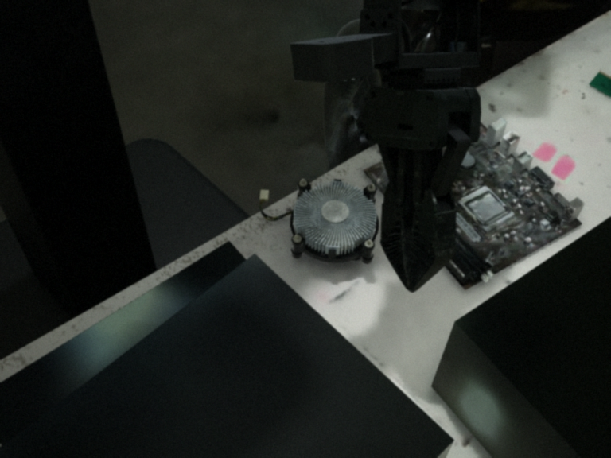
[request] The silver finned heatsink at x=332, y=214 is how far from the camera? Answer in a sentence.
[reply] As far as I can tell, the silver finned heatsink at x=332, y=214 is 822 mm from the camera.
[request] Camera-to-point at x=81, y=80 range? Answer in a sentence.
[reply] The point at x=81, y=80 appears at a camera distance of 923 mm.
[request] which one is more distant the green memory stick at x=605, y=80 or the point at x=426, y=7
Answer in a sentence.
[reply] Given the green memory stick at x=605, y=80 and the point at x=426, y=7, the farther one from the lens is the green memory stick at x=605, y=80.
